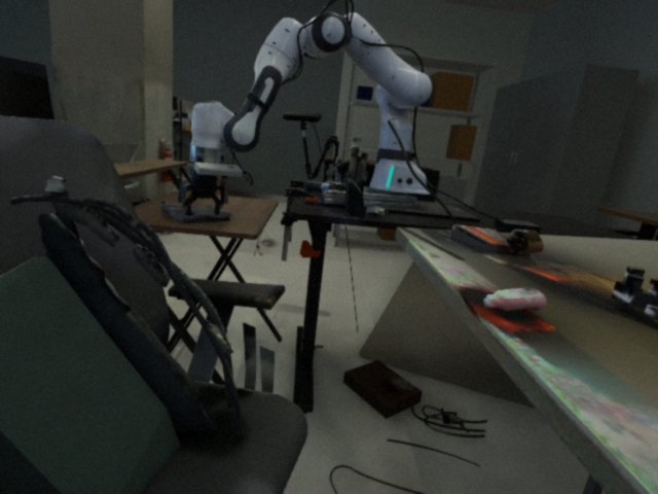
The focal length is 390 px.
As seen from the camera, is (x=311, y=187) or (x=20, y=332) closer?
(x=20, y=332)

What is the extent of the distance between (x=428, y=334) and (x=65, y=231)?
1934 millimetres

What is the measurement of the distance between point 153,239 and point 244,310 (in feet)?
5.67

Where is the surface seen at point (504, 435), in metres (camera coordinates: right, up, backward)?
(0.659, -0.709, -1.461)

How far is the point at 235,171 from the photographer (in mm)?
1149

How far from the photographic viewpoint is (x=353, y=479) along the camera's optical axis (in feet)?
3.94

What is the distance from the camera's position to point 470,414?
61.48 inches

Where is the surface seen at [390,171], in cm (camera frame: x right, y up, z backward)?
(21.0, 25.9, -133.4)

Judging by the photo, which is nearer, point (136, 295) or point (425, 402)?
point (136, 295)

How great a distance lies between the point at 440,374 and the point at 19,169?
171.9 cm

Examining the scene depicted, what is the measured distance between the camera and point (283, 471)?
24.60 inches

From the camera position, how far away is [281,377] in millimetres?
1663

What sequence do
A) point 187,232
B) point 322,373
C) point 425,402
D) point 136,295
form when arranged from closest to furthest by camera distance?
point 136,295
point 187,232
point 425,402
point 322,373

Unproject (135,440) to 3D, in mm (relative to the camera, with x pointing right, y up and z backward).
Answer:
(-283, -283, -567)

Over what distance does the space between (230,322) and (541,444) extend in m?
1.50

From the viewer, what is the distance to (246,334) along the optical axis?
834 mm

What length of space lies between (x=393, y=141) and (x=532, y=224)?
20.47 inches

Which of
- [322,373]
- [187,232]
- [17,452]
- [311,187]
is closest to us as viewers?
[17,452]

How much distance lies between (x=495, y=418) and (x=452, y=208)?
0.85m

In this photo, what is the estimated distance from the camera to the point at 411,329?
7.289 feet

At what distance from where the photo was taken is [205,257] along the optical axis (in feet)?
9.99

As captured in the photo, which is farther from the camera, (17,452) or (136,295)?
(136,295)

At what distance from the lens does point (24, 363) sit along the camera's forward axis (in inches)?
19.14
